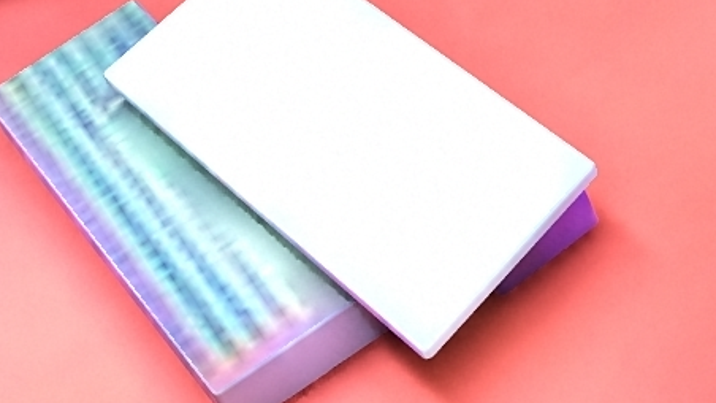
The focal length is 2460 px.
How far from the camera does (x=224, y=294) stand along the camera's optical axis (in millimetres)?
327

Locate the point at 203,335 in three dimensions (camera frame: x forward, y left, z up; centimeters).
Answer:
(32.3, 2.0, -1.8)

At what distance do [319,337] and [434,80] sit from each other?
0.041 meters

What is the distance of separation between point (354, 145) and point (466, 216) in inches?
1.02

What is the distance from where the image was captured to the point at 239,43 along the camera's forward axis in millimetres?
359

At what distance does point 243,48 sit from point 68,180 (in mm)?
32

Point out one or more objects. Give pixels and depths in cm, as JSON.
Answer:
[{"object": "white flat block", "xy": [396, 216], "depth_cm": 31.7}]

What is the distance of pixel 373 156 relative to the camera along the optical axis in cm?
32.8

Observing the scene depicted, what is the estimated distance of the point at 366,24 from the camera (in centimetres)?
35.0

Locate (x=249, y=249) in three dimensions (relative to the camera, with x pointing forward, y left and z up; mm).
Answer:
(332, 15, -7)

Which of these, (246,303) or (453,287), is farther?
(246,303)

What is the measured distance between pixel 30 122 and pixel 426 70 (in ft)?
0.230

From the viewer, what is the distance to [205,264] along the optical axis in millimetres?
334

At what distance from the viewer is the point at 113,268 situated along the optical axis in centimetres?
34.4

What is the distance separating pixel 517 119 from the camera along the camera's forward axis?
1.056 feet

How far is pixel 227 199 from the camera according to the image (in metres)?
0.342
